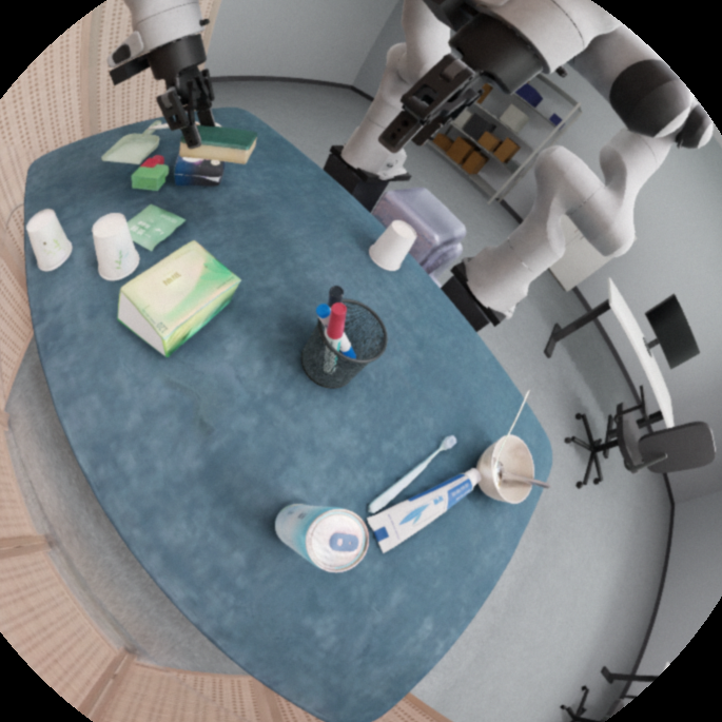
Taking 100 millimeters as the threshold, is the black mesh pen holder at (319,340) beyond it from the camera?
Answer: Yes
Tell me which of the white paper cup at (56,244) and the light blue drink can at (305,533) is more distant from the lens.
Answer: white paper cup
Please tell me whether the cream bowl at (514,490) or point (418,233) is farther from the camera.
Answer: point (418,233)
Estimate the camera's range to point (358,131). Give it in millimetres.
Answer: 644
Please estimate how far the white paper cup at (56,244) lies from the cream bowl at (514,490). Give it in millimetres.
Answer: 862
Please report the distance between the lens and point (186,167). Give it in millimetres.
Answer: 426
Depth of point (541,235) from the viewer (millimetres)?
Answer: 491
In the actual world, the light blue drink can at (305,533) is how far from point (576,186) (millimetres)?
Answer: 656
